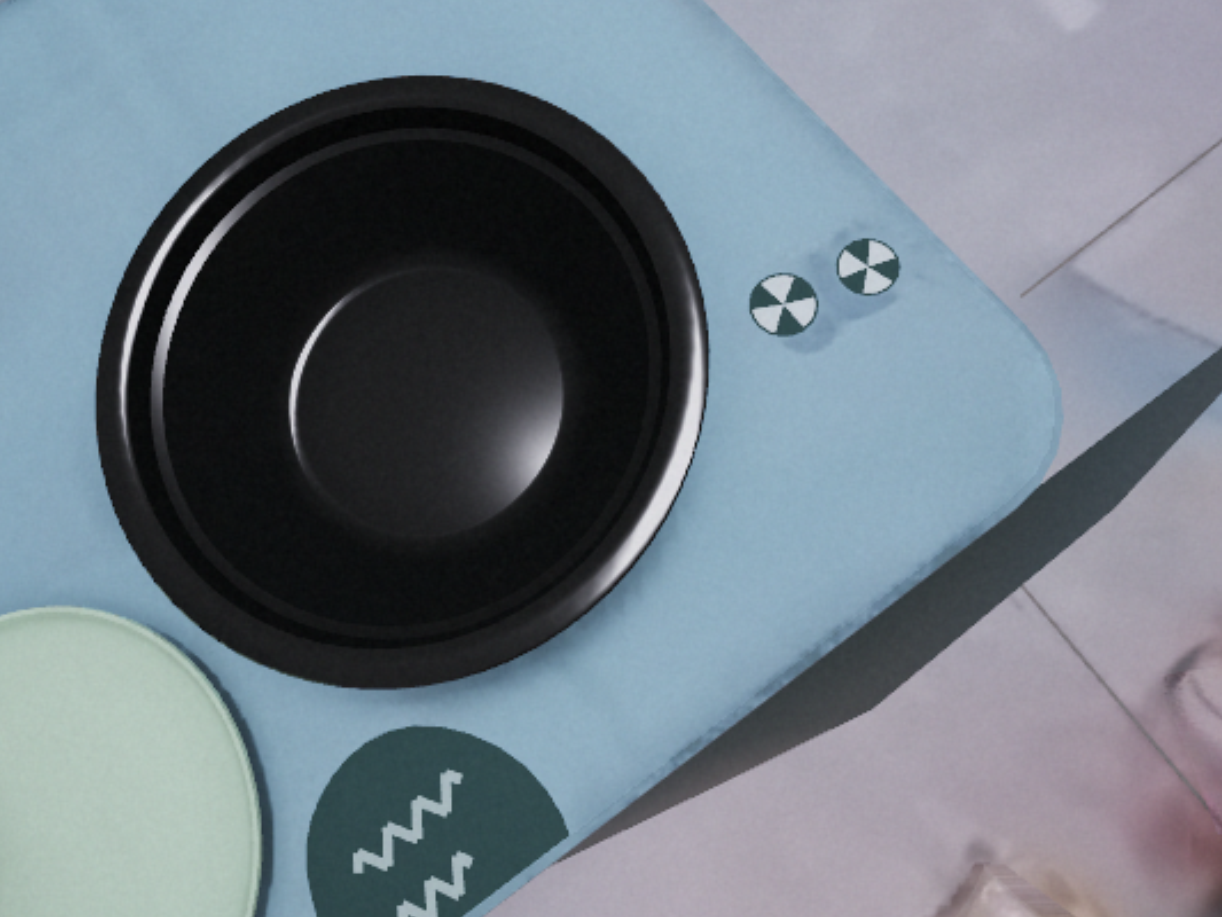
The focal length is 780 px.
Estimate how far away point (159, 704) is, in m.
0.233
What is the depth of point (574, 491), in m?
0.215
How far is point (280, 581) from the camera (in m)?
0.206
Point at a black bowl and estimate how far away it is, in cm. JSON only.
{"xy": [319, 475], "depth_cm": 23.9}
